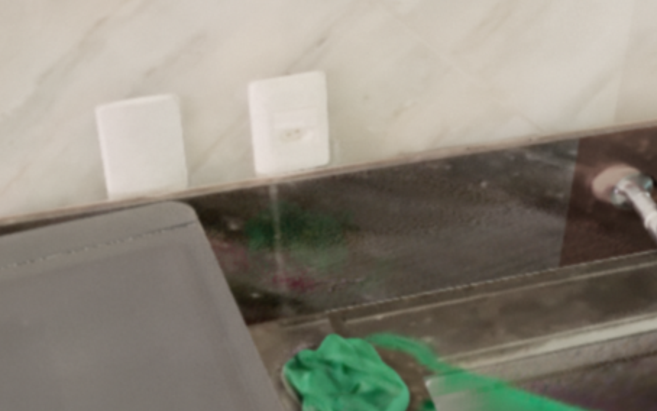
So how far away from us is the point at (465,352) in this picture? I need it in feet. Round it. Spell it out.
five feet
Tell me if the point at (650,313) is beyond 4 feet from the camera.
yes
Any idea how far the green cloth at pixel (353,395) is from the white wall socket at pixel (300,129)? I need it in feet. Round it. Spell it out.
one foot
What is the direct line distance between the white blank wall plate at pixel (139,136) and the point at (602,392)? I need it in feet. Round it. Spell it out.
two feet
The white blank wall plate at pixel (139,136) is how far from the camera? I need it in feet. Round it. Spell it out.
four feet
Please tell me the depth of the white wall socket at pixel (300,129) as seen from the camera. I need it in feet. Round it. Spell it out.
four feet
